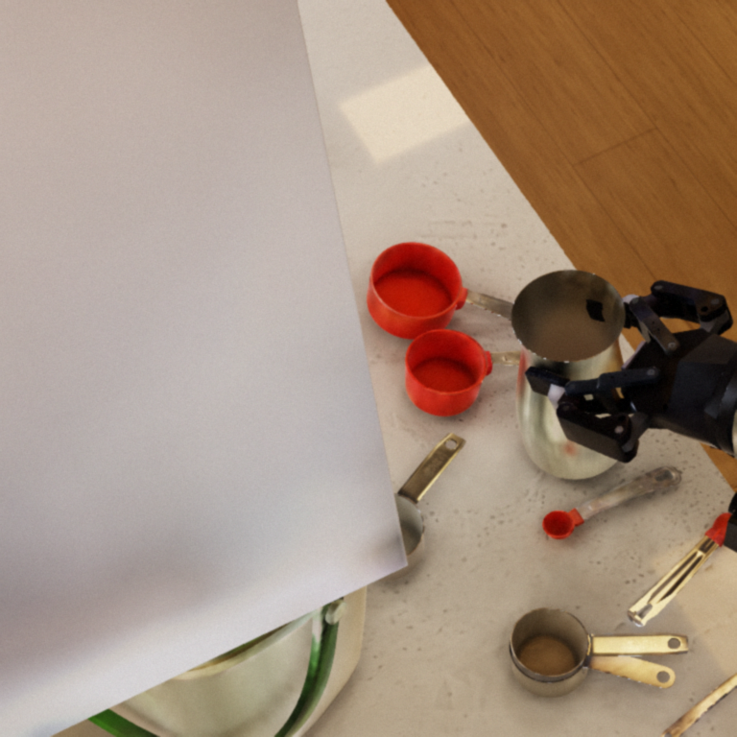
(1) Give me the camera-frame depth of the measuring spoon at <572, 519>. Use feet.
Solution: 5.1
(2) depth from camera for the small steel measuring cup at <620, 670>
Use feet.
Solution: 4.8
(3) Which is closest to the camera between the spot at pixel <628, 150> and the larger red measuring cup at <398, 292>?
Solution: larger red measuring cup at <398, 292>
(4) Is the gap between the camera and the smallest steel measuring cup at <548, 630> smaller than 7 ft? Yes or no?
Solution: Yes.
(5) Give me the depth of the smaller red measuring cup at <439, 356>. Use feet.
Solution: 5.4
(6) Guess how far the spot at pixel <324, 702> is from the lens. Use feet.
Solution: 4.8
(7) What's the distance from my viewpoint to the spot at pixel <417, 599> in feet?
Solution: 5.0
